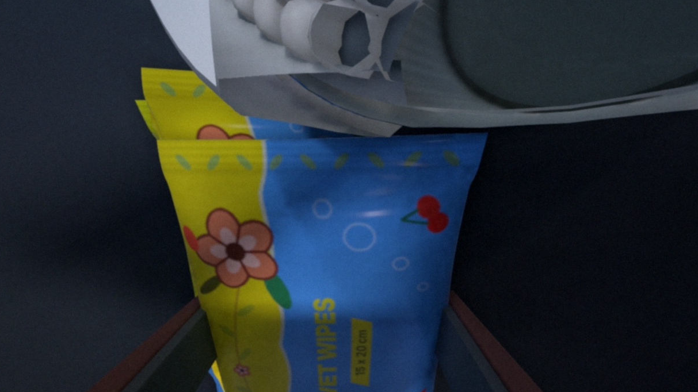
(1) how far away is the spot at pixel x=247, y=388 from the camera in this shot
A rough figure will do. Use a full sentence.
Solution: From where the picture was taken, the spot at pixel x=247, y=388 is about 0.08 m away.
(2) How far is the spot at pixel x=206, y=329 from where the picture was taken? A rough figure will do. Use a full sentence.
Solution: The camera sees the spot at pixel x=206, y=329 at a depth of 0.07 m.
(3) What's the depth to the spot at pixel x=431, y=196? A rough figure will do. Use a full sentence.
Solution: In camera coordinates, the spot at pixel x=431, y=196 has a depth of 0.06 m.
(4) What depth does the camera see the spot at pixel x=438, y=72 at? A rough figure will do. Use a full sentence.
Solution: The camera sees the spot at pixel x=438, y=72 at a depth of 0.06 m.
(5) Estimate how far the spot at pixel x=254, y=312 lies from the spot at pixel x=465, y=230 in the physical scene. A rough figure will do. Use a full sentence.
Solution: The distance from the spot at pixel x=465, y=230 to the spot at pixel x=254, y=312 is 0.08 m.
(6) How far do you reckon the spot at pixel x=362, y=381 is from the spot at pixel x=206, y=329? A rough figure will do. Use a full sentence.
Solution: Taking depth into account, the spot at pixel x=362, y=381 and the spot at pixel x=206, y=329 are 0.05 m apart.
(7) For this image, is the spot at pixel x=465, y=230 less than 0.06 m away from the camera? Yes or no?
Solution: No
